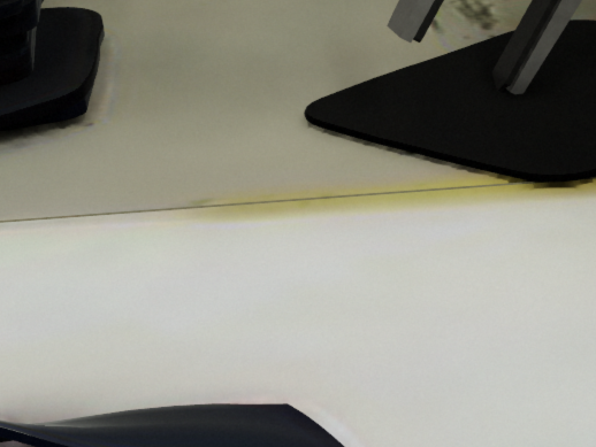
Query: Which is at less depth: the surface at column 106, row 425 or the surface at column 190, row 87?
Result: the surface at column 106, row 425
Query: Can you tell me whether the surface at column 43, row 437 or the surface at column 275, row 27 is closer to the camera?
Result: the surface at column 43, row 437
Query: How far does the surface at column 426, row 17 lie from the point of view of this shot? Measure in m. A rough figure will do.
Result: 0.85 meters
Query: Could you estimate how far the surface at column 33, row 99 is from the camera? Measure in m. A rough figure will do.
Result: 0.86 meters
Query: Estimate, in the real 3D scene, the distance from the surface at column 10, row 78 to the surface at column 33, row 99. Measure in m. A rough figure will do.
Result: 0.02 meters
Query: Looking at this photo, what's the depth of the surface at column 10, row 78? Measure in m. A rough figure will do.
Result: 0.88 meters
